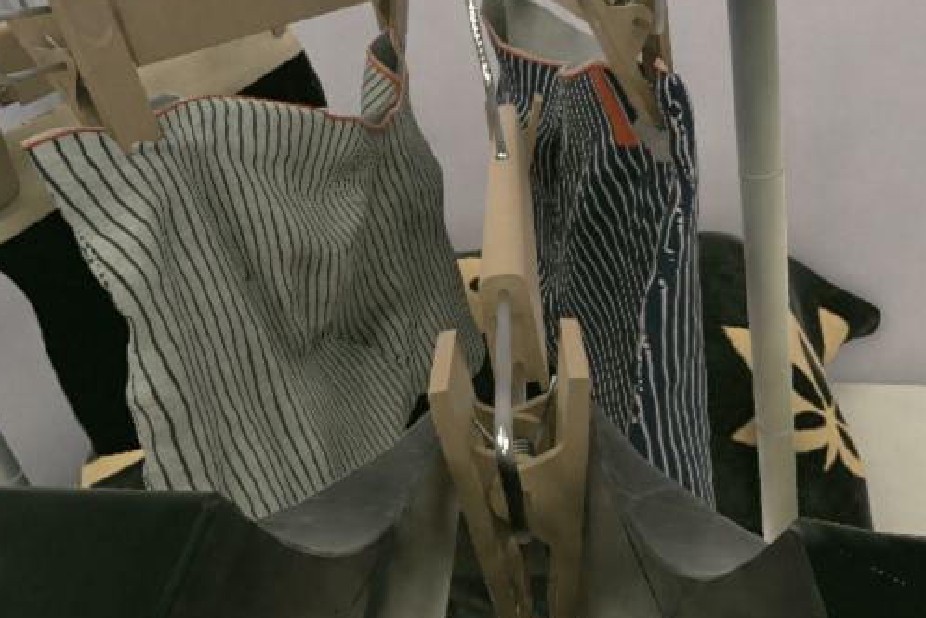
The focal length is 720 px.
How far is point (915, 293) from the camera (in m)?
0.683
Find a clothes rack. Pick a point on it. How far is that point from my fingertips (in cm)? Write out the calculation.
Where the fingertips would meet: pixel (521, 388), depth ≈ 14.5 cm
Clothes rack: pixel (757, 21), depth ≈ 32.4 cm
Forward = object depth - fingertip depth = 32.4 - 14.5 = 17.9 cm
Right of the fingertips ≈ 10.8 cm
Down from the fingertips ≈ -13.6 cm
Total distance = √(forward² + right² + down²) = √(17.9² + 10.8² + (-13.6)²) = 24.9 cm
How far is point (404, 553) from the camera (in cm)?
8.6
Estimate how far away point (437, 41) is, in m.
0.662
